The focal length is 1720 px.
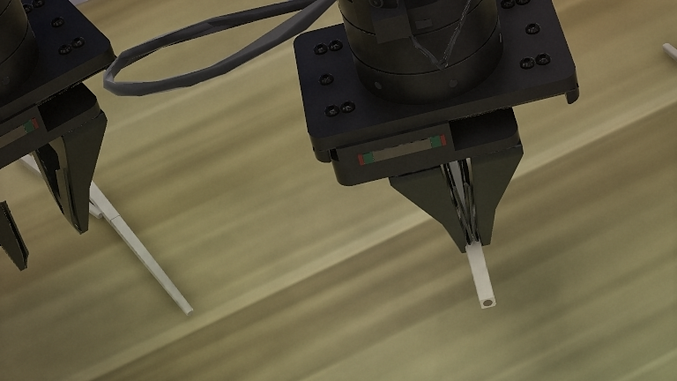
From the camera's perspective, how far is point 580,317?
790 millimetres

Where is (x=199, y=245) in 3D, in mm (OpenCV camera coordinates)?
(-70, 28, 870)

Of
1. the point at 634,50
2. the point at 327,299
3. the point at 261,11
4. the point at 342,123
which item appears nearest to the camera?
the point at 342,123

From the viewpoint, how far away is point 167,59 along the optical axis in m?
0.98

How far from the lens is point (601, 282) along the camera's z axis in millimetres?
803

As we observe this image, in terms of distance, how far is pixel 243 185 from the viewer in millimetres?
896

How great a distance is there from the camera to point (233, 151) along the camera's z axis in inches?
36.08

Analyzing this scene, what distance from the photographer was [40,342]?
2.761ft

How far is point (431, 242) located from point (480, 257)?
0.14 m

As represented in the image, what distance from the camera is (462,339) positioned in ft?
2.60

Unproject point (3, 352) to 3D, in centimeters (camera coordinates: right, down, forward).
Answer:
(-16.4, 7.9, 84.1)

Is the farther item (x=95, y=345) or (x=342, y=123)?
(x=95, y=345)

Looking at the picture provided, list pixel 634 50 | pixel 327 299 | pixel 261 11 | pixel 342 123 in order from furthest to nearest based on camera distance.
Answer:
pixel 634 50
pixel 327 299
pixel 261 11
pixel 342 123

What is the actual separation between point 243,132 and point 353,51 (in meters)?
0.29

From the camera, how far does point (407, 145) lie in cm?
63.9

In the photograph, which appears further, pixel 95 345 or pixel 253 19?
pixel 95 345

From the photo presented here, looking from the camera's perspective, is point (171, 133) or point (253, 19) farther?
point (171, 133)

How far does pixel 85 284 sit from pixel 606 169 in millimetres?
267

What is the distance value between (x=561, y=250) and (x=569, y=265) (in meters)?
0.01

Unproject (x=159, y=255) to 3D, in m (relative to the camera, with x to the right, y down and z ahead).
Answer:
(-0.091, 0.033, 0.870)

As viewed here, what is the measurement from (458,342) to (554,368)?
4.8 centimetres

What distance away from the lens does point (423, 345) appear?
79.5 centimetres

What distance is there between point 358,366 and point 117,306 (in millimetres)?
133
